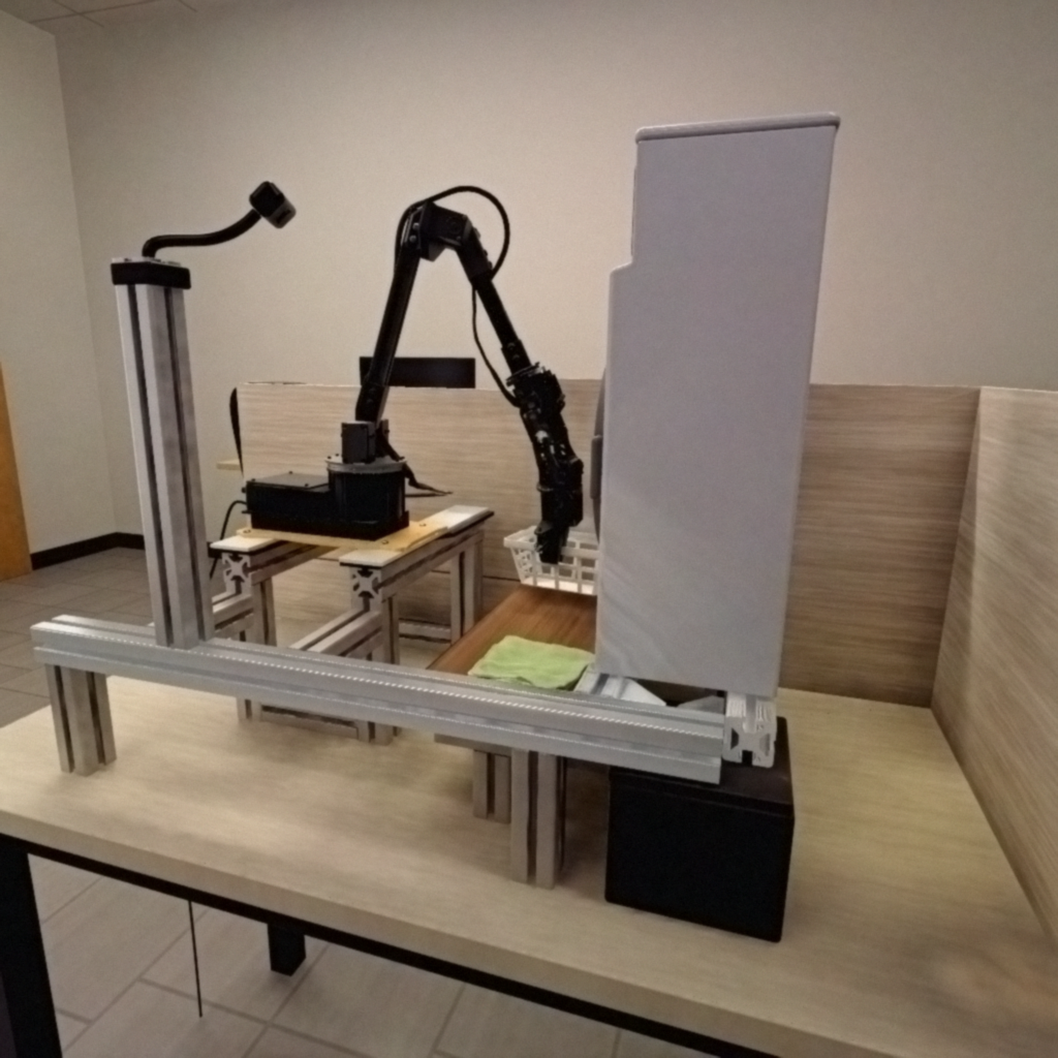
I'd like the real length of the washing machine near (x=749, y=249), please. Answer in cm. ~44.3 centimeters
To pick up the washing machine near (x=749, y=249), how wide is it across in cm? ~15.6 centimeters
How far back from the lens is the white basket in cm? ~97.6 centimeters
